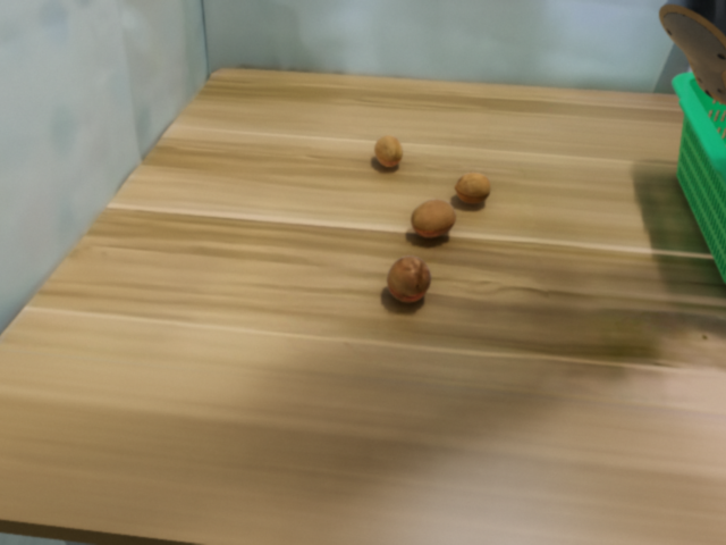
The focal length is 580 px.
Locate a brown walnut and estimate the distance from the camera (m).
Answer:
(478,183), 0.573 m

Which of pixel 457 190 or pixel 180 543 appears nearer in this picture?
pixel 180 543

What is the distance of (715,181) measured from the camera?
0.514 meters

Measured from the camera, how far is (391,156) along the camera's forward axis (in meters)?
0.619

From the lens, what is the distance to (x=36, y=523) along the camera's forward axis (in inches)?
13.78

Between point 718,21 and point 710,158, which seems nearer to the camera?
point 718,21

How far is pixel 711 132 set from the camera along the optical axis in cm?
50.5

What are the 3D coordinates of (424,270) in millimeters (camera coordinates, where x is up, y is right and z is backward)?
(1, 51, -474)

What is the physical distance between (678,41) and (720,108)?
308 mm

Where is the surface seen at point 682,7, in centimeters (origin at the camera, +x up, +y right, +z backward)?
(14.7, 17.7, -32.1)

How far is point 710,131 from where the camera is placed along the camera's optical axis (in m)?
0.506

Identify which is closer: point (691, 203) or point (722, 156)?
point (722, 156)

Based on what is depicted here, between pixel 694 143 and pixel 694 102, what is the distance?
40mm

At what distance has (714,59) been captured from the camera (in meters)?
0.335

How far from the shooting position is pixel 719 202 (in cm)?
50.6

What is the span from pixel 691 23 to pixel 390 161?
337 millimetres

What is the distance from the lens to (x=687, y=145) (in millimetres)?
585

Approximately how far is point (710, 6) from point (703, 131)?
224 mm
